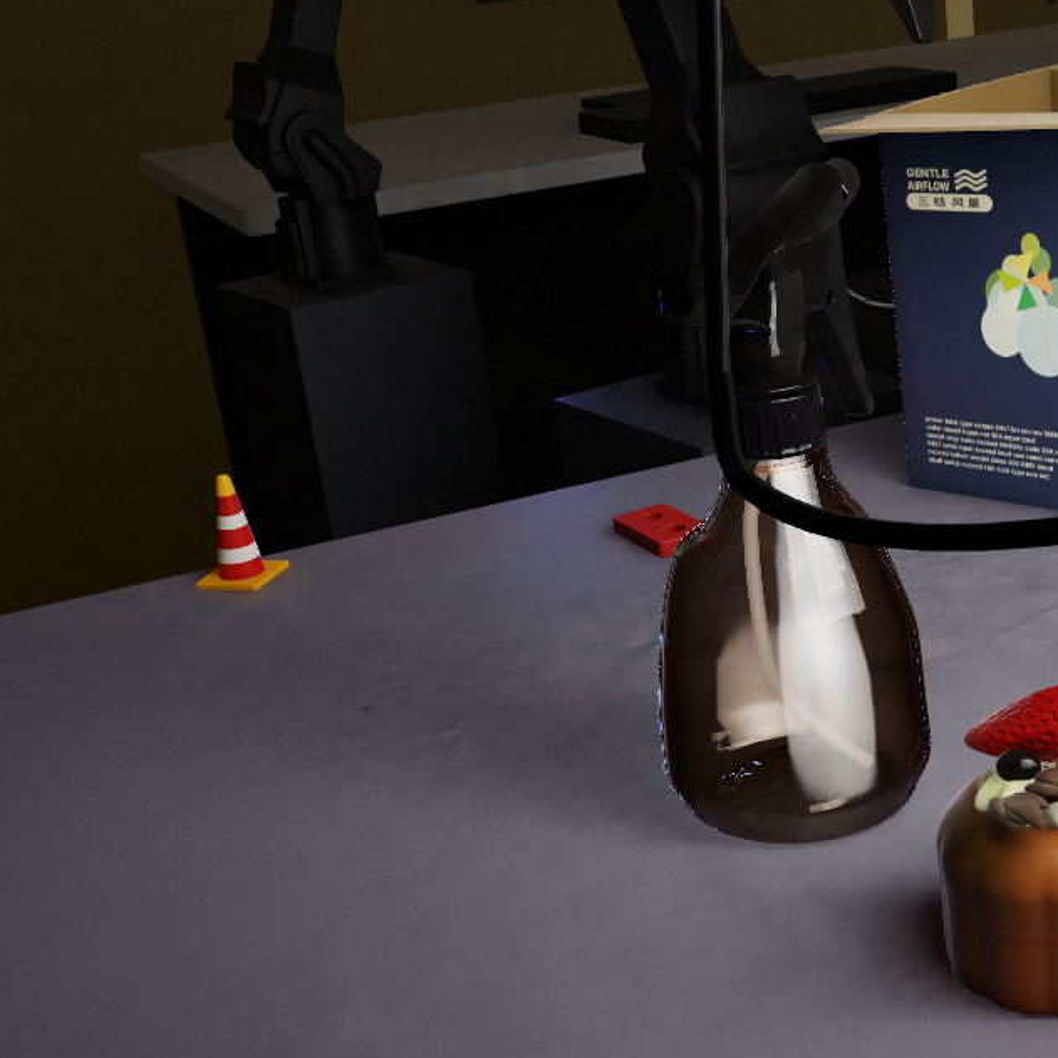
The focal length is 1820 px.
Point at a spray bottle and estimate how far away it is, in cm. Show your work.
Pixel: (745, 694)
Opposite edges: (659, 656), (921, 656)
Size in pixels = 921 - 659 = 262 px
Real size ≈ 7.3 cm
Depth = focal length × real size / size in pixels = 1820 × 7.3 / 262 = 50.7 cm
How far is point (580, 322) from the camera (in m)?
2.43
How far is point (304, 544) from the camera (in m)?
1.36
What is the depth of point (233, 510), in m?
0.73
